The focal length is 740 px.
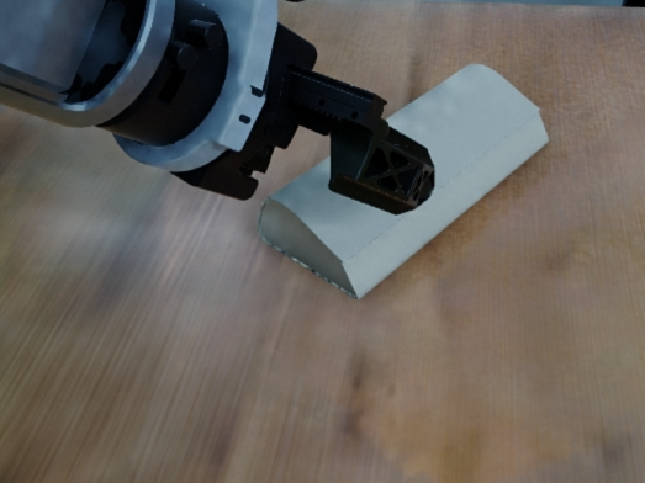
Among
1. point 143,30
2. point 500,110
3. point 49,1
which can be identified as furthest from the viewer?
point 500,110

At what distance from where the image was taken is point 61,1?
0.17 m

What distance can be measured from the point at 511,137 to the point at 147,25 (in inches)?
10.09

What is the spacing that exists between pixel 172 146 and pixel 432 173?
113 millimetres

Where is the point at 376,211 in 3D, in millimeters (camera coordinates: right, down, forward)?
(26, -14, 349)

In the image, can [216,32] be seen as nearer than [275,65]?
Yes

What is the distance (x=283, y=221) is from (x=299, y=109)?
0.323 ft

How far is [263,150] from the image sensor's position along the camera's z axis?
0.855 feet

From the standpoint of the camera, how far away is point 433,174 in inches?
11.83

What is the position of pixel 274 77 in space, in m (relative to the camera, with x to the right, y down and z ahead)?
(-0.016, -0.054, 0.241)

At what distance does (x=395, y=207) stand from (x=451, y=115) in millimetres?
129

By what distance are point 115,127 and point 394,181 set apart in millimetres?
99

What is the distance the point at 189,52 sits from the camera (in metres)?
0.21

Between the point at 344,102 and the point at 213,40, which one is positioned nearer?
the point at 213,40

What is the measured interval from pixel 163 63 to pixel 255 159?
5.9 centimetres

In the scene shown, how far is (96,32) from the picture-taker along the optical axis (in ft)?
0.72

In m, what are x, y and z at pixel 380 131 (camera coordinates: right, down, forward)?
(0.019, -0.036, 0.242)

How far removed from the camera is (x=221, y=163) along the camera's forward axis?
0.25 metres

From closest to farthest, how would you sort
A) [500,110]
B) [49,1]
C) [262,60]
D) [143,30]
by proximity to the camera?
[49,1], [143,30], [262,60], [500,110]

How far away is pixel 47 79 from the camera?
0.18 metres

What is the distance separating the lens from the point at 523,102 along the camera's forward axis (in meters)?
0.42

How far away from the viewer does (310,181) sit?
35.1 cm

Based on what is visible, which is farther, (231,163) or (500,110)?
(500,110)
